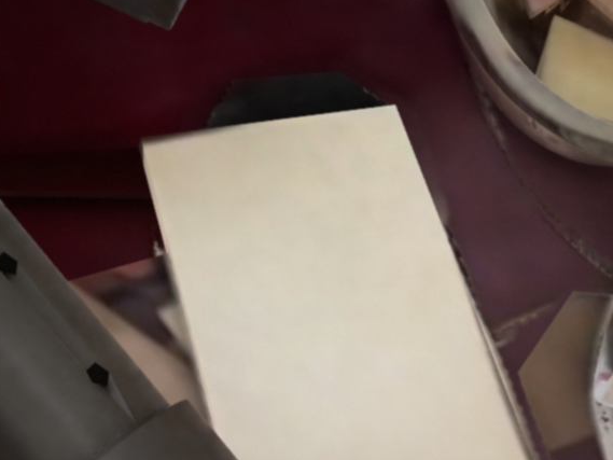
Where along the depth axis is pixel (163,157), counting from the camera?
approx. 36in
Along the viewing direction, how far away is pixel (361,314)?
approx. 36in
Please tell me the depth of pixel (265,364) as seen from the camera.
approx. 35in
